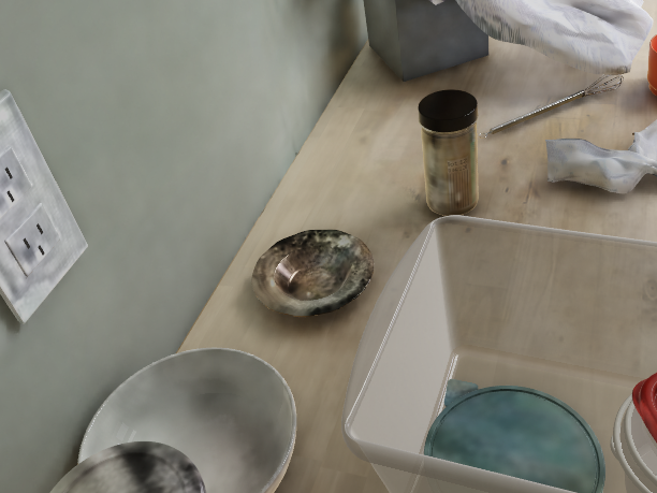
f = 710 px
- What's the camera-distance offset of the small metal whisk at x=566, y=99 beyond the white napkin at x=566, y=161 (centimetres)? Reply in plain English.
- My estimate is 10.3 cm.
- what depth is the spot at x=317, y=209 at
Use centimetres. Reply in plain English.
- Roughly 69.2 cm from the viewpoint.
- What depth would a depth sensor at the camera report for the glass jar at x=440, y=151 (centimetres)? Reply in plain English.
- Estimated at 60.5 cm.
